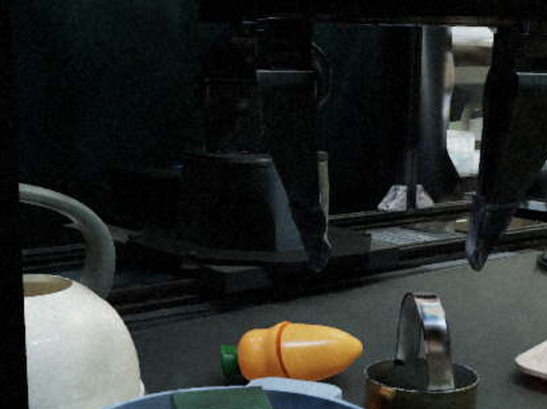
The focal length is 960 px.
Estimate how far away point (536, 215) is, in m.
1.18
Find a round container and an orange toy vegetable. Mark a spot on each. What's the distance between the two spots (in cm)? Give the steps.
Round container: at (404, 392), depth ≈ 45.1 cm
Orange toy vegetable: at (265, 346), depth ≈ 54.5 cm
Gap in the image plane ≈ 6.8 cm
Depth gap = 54.5 − 45.1 = 9.4 cm
Total distance = √(gap in the image plane² + depth gap²) = √(6.8² + 9.4²) = 11.6 cm
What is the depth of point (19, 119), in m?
0.87
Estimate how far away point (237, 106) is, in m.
0.79
